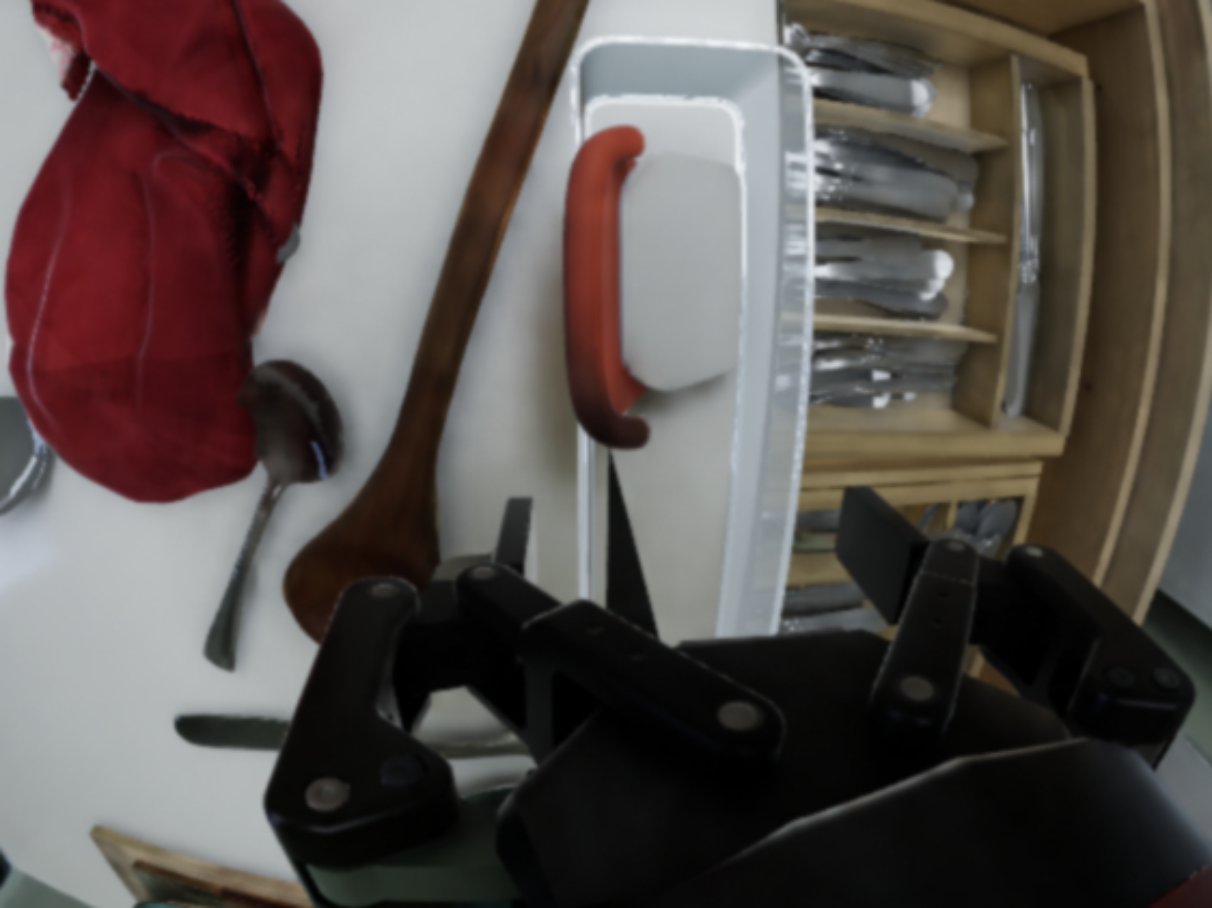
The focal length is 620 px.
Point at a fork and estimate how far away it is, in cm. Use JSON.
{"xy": [898, 279], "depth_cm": 36.7}
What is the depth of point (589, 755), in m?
0.071
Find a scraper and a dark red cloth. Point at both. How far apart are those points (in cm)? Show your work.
Scraper: pixel (678, 315), depth ≈ 17.1 cm
Dark red cloth: pixel (126, 231), depth ≈ 17.8 cm
Gap across the image ≈ 19.1 cm
Depth gap = 17.8 − 17.1 = 0.7 cm
Distance = √(gap across the image² + depth gap²) = √(19.1² + 0.7²) = 19.1 cm
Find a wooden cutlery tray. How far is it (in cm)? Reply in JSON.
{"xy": [1042, 76], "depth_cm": 29.9}
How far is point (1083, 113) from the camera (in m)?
0.280
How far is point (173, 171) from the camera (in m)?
0.165
